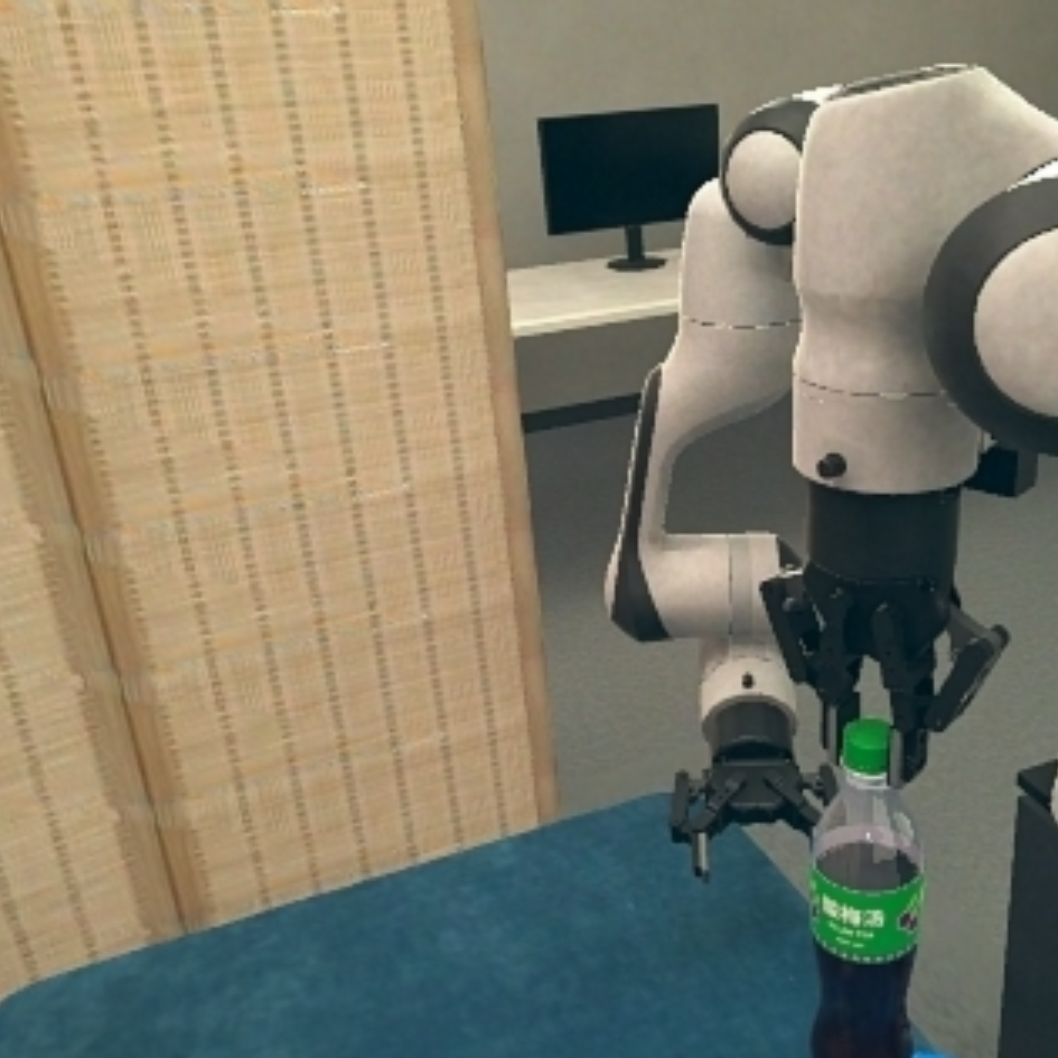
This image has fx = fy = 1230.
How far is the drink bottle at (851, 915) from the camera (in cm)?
66.5
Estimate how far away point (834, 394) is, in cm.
54.4
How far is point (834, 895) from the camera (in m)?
0.66
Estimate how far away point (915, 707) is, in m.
0.62
